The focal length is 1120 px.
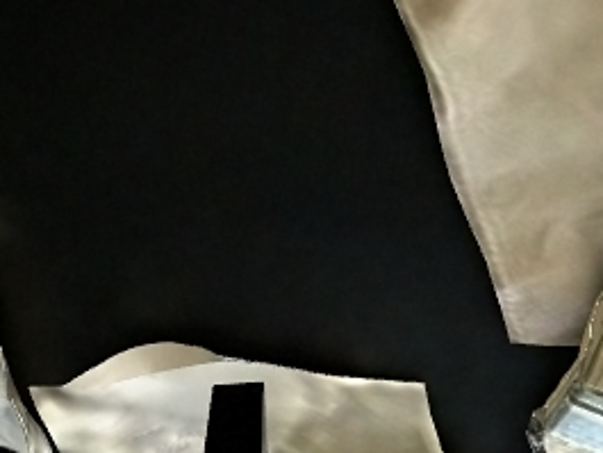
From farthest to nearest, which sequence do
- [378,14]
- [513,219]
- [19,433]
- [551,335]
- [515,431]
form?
1. [19,433]
2. [515,431]
3. [551,335]
4. [513,219]
5. [378,14]

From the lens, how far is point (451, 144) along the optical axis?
0.972ft

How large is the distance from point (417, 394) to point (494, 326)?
49 mm

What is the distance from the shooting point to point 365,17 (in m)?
0.29

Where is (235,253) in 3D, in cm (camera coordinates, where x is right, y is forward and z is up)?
(-2.2, 37.3, -0.9)

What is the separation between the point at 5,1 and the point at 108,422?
17.8cm

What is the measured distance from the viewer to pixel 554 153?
0.29 metres

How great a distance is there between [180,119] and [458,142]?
89 millimetres

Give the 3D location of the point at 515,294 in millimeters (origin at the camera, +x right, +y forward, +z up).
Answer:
(63, 327, -20)

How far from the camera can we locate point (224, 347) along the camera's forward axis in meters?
0.41

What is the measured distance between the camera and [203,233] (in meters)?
0.37

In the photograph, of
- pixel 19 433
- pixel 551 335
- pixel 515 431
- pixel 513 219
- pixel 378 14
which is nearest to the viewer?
pixel 378 14

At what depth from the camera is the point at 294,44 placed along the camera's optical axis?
0.987 ft

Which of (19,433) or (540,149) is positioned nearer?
(540,149)

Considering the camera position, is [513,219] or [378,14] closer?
[378,14]

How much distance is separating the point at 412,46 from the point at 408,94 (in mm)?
16

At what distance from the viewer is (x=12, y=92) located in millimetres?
358

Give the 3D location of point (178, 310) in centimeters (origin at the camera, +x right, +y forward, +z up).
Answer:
(-4.4, 40.8, -3.0)

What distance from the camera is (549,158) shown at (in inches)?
11.47

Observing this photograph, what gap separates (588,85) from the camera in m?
0.27

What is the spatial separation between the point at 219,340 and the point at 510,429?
0.360 feet

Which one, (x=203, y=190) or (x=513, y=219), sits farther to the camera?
(x=203, y=190)

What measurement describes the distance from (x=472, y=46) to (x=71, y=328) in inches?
9.10
